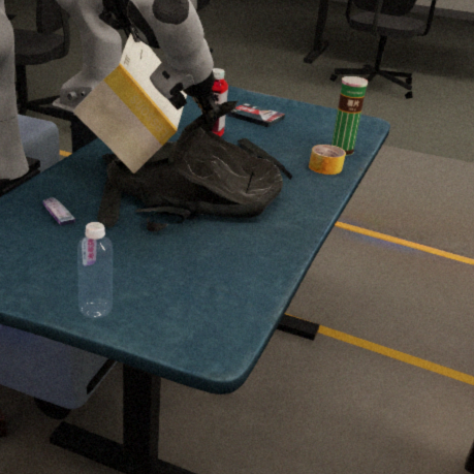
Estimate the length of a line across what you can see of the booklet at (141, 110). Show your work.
Physical span ≈ 20.6 cm
Edge pixels: (107, 76), (169, 138)
Span in the image = √((169 - 107)² + (138 - 76)²) = 88 px
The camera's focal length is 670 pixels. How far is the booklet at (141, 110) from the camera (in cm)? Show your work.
Depth = focal length · physical span / span in the image = 670 · 20.6 / 88 = 156.8 cm
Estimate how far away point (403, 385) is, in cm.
225.9
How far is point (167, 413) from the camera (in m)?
2.078
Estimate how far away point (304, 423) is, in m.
2.080
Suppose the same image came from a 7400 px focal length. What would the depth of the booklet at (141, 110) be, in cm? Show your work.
Depth = focal length · physical span / span in the image = 7400 · 20.6 / 88 = 1732.3 cm
